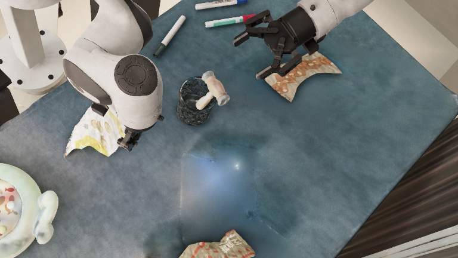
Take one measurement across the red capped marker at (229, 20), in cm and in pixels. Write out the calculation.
Physical size ≈ 10.4 cm
Opposite edges: (205, 24), (243, 19)
Apparent size = √((243 - 205)² + (24 - 19)²) = 38 px
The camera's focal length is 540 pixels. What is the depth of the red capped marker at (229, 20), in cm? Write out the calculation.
Depth = focal length · physical size / apparent size = 540 · 10.4 / 38 = 147.8 cm
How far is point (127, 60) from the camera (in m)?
0.873
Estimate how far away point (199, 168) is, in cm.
127.6
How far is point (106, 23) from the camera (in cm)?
92.2
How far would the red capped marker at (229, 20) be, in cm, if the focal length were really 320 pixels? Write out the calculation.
Depth = focal length · physical size / apparent size = 320 · 10.4 / 38 = 87.6 cm
